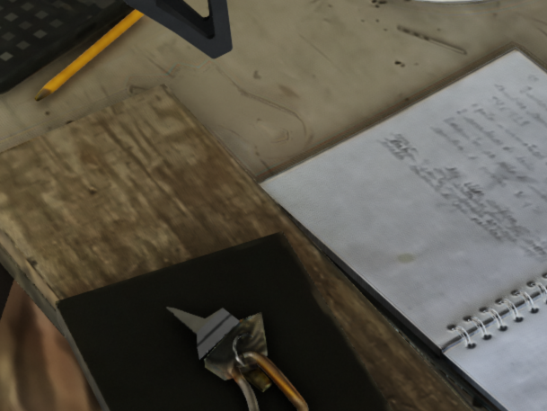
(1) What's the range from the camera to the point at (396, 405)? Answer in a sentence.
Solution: In camera coordinates, the point at (396, 405) has a depth of 1.68 metres.
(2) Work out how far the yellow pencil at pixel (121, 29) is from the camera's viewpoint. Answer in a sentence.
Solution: Along the camera's viewing axis, the yellow pencil at pixel (121, 29) is 1.98 metres out.
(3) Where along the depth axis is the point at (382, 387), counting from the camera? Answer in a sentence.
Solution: Along the camera's viewing axis, the point at (382, 387) is 1.69 metres out.
